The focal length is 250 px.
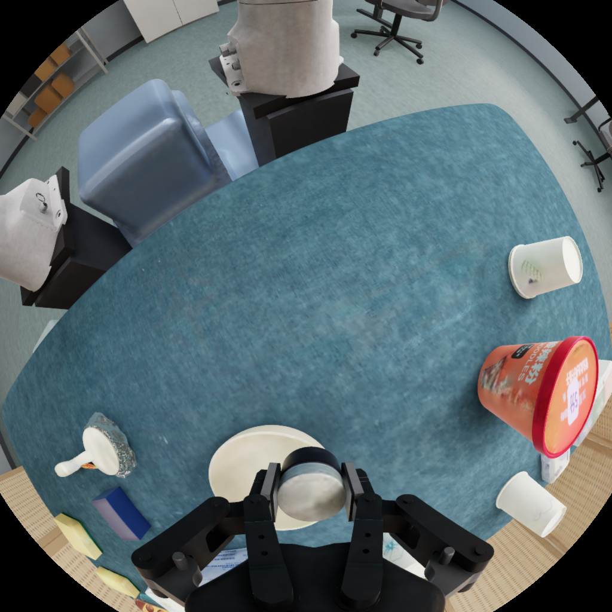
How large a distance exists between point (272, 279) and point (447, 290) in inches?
7.53

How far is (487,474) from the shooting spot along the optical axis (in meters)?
0.226

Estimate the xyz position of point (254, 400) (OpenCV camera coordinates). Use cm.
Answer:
(-5.3, 9.7, 23.7)

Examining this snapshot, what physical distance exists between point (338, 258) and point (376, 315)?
0.226 feet

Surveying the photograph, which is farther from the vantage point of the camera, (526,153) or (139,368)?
(526,153)

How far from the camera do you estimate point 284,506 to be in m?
0.109

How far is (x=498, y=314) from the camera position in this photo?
24.2 centimetres

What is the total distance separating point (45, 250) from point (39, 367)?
205 millimetres

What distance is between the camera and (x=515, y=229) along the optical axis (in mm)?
249

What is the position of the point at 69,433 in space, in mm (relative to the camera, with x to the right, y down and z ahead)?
(-389, 209, 232)

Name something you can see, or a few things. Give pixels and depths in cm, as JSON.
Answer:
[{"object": "white paper cup", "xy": [563, 255], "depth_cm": 15.6}, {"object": "rectangular box", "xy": [117, 503], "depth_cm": 19.9}, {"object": "white handled utensil", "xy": [100, 435], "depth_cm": 20.2}]

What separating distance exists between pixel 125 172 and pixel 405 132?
0.401 m

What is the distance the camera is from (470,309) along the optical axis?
24.2 cm

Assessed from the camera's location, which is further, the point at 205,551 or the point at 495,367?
the point at 495,367

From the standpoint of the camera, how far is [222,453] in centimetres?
19.2

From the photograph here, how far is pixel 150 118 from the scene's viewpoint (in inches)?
9.17

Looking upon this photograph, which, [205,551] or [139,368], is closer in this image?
[205,551]

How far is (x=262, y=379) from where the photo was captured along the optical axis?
23.9 cm
